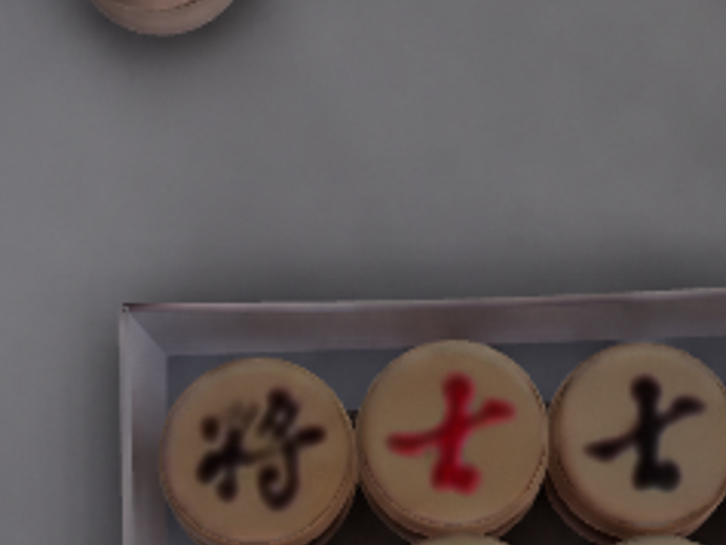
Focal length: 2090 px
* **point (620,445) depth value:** 0.282 m
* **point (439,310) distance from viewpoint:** 0.290 m
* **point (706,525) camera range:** 0.301 m
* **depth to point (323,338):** 0.302 m
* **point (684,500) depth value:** 0.280 m
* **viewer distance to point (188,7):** 0.316 m
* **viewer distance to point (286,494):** 0.281 m
